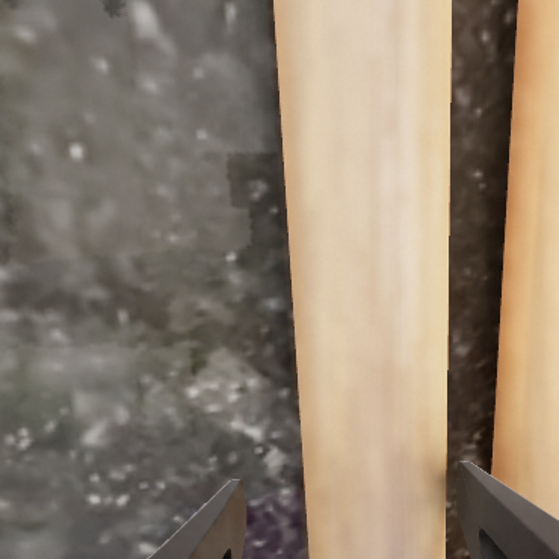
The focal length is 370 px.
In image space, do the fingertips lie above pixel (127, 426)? No.
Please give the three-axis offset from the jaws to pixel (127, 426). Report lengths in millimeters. Should be 64 millimetres left, 9 millimetres up and 16 millimetres forward.
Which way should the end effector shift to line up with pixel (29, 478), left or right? Left for pixel (29, 478).
